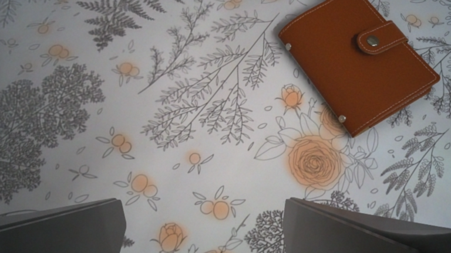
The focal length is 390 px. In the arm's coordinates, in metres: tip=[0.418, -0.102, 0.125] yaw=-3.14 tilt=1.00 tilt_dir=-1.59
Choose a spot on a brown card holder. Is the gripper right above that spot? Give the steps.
Brown card holder: at (362, 96)
Where the gripper would land: (208, 249)
Gap right in the picture ≈ 0.112 m
Gap up in the picture ≈ 0.107 m
Picture right, in the arm's axes = (cos(yaw), sin(yaw)) = (cos(-3.14), sin(-3.14)) = (-1.000, -0.002)
Picture up, in the arm's axes = (-sin(yaw), cos(yaw)) = (0.002, -1.000)
Move = gap right · picture right + gap up · picture up = 0.112 · (-1.000, -0.002) + 0.107 · (0.002, -1.000) = (-0.112, -0.107) m
Target = tip + move = (0.418, -0.102) + (-0.112, -0.107) = (0.306, -0.209) m
Distance to move = √((-0.112)² + (-0.107)²) = 0.155 m
Lined up (within 0.02 m)? 0.155 ≥ 0.02, so no
